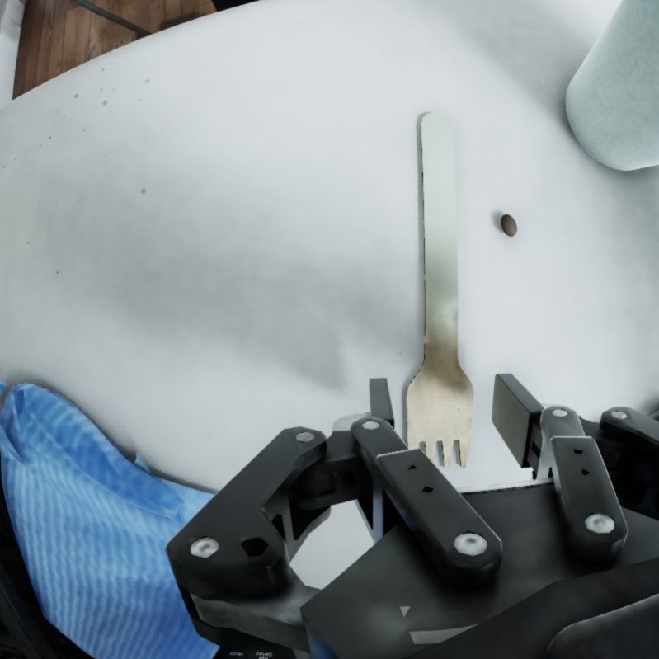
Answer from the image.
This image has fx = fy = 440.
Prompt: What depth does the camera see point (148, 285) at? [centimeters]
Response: Somewhere near 18.9 cm.

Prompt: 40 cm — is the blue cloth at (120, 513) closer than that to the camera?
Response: yep

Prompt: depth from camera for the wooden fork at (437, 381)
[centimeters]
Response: Maybe 18.0 cm.

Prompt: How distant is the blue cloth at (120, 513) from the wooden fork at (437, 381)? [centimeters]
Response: My estimate is 16.4 cm.

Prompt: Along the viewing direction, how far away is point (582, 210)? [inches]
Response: It's about 6.8 in away.

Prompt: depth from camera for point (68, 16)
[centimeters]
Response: That's 109.1 cm.

